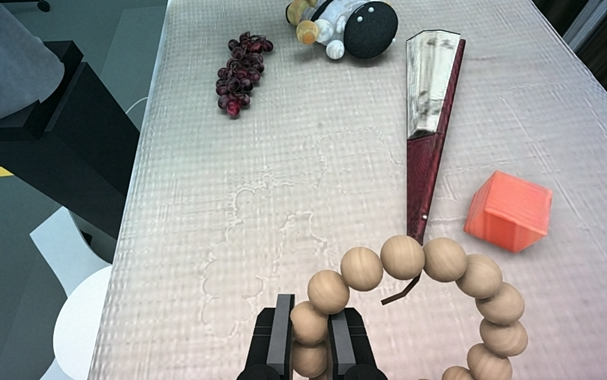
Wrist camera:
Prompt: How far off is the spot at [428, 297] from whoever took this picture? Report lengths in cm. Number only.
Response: 29.0

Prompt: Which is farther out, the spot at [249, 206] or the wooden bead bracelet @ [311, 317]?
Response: spot at [249, 206]

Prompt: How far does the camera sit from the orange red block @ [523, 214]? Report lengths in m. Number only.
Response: 0.275

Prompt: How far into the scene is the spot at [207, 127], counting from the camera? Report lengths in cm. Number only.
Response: 40.4

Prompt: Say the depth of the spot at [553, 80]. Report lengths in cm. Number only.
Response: 42.3

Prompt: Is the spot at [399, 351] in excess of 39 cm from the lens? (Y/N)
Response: N

